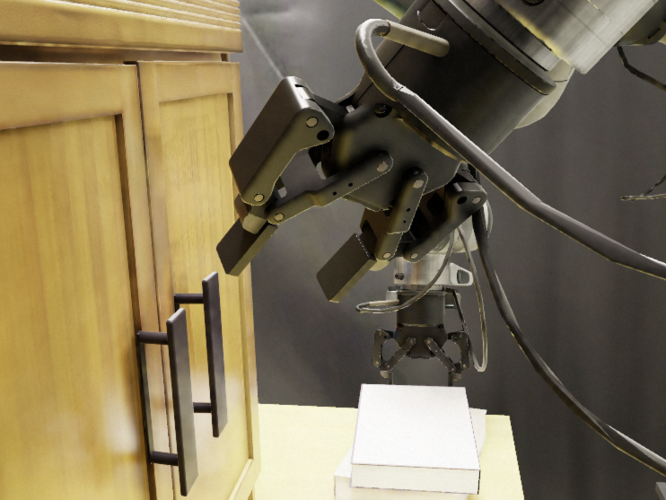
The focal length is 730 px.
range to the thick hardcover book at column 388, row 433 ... 1001 mm.
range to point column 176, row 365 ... 510 mm.
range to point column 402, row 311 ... 1145 mm.
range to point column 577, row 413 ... 339 mm.
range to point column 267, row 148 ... 329 mm.
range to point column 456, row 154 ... 335 mm.
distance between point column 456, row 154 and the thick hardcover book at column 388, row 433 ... 726 mm.
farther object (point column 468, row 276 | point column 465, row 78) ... Point column 468, row 276.
